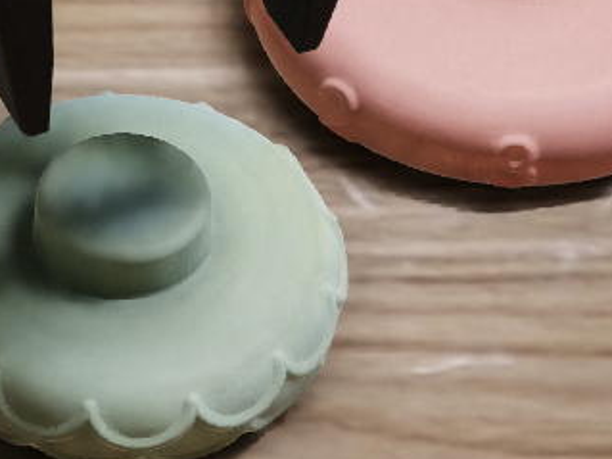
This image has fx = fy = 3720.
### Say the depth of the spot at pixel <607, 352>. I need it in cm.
56.2 centimetres.

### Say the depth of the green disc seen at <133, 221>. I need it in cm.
54.0 centimetres.

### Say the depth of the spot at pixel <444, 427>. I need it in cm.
55.1 centimetres.

